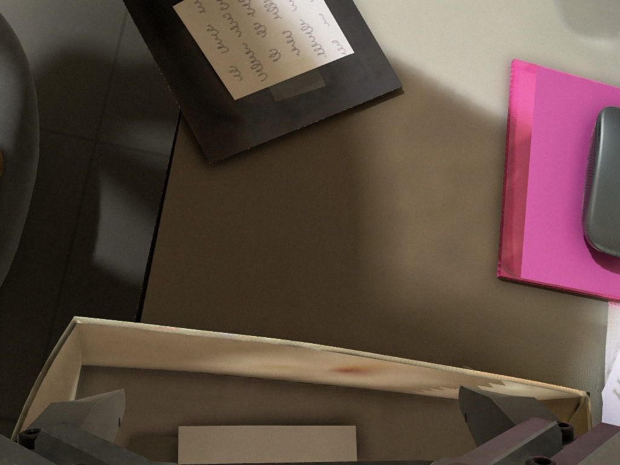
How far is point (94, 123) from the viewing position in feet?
3.812

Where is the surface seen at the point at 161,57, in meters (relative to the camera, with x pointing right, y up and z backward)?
(-0.087, 0.102, -0.410)

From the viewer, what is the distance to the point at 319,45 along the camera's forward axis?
43.5cm

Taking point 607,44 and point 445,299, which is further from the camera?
point 607,44

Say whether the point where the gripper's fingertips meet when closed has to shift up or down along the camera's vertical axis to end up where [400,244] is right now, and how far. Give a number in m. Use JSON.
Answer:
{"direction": "up", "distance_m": 0.044}

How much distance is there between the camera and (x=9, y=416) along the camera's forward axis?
3.305 ft

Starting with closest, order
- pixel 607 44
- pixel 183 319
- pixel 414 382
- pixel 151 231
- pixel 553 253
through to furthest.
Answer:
pixel 414 382 → pixel 183 319 → pixel 553 253 → pixel 607 44 → pixel 151 231

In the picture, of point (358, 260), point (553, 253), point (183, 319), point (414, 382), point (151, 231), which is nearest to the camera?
point (414, 382)

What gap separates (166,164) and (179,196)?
0.803m

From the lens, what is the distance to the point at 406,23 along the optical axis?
470mm

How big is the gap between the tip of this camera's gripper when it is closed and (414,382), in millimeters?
125

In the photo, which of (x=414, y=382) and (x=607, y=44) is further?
(x=607, y=44)

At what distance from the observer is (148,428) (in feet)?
1.155

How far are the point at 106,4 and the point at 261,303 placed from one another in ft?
3.280

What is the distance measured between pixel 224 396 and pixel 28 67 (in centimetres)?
74.0

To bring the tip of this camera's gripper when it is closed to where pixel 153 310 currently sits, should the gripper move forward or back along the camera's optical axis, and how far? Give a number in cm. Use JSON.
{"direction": "forward", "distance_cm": 14.1}

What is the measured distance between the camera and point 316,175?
421mm

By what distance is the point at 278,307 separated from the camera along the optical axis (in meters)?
0.392

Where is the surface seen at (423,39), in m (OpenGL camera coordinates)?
(0.076, 0.129, -0.470)

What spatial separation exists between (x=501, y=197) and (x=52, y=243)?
0.826 metres

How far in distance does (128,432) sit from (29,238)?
0.815 meters

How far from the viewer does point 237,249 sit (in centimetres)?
39.5

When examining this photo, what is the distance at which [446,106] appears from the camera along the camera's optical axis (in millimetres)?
460

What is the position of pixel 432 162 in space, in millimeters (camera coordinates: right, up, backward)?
(77, 44, -445)

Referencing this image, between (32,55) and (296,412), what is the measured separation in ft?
3.255

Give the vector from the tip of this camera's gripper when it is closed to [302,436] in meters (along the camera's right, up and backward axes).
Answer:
(0.002, -0.055, -0.131)

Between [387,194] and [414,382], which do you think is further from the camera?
[387,194]
